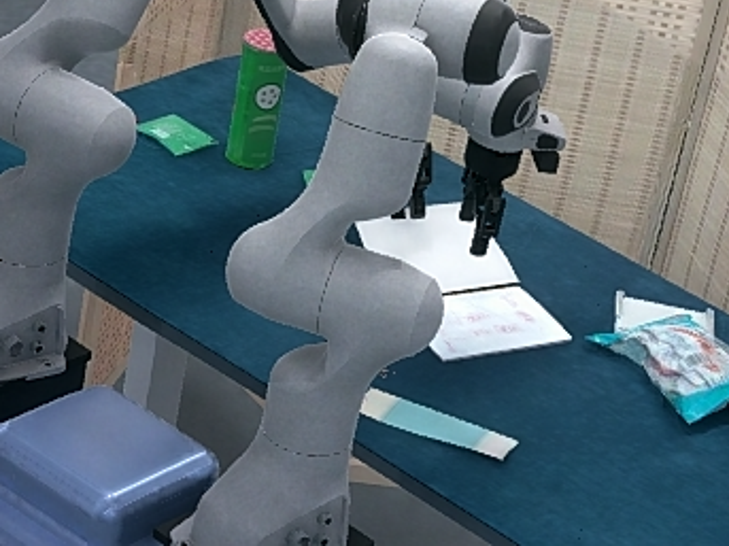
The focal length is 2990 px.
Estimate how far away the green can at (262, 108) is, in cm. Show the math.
True size: about 6.8 cm
Edge pixels: (234, 104), (280, 112)
Size in pixels = sqrt((280 - 234)^2 + (112 - 104)^2) = 47 px
Distance = focal length * true size / size in pixels = 2990 * 6.8 / 47 = 432.6 cm
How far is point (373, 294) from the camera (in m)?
3.367
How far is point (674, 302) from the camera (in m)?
4.267
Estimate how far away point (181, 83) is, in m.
4.579
